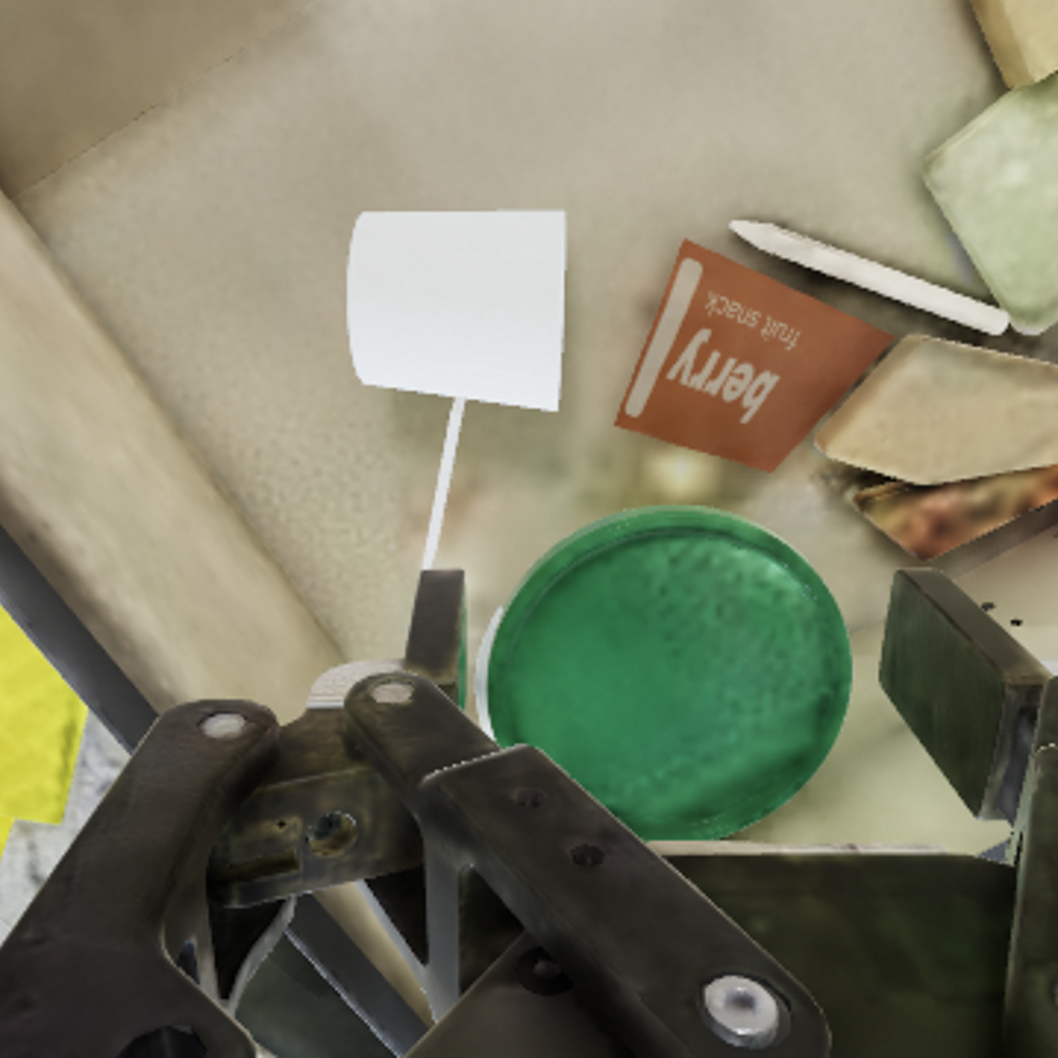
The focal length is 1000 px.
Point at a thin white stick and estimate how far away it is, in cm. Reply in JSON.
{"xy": [956, 307], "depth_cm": 27.3}
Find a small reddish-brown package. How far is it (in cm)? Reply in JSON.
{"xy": [700, 374], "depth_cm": 28.0}
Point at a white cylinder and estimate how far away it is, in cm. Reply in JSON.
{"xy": [489, 277], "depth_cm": 23.4}
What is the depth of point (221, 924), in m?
0.11
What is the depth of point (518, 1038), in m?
0.07
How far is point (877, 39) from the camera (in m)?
0.26
